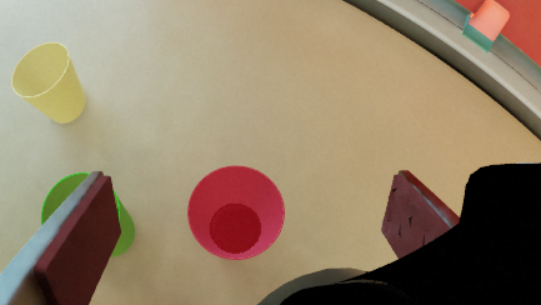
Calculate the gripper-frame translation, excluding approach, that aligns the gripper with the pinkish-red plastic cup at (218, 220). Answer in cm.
Jog 2.2 cm to the left and 13.9 cm down.
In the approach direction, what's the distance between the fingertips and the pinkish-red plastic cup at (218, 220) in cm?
Still 19.5 cm.
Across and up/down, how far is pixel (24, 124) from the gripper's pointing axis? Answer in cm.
To line the gripper up with pixel (24, 124) in its own frame, it should move 28.4 cm to the left and 6.0 cm down.
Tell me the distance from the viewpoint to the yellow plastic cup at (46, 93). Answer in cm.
30.2 cm or so.
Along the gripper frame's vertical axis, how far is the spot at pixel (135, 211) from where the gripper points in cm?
I'd say 13.5 cm down.
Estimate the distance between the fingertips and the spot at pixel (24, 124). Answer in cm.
Something like 40.2 cm.
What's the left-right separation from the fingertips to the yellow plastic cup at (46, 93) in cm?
It's 20.1 cm to the left.
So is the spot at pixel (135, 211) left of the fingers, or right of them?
Hmm, left.
